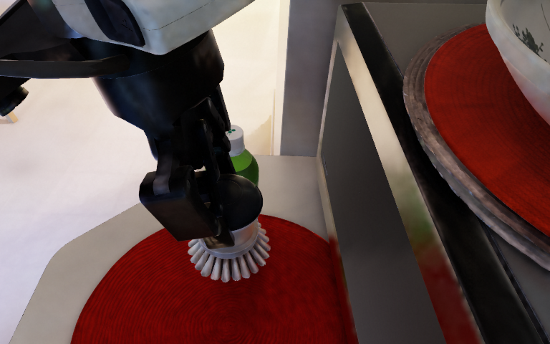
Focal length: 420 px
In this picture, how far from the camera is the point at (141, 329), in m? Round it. 0.51 meters
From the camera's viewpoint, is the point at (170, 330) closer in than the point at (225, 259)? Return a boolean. False
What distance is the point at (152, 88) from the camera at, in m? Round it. 0.22 meters
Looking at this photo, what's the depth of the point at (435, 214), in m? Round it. 0.27 meters
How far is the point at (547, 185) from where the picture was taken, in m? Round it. 0.26 meters
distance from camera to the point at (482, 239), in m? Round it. 0.25 meters
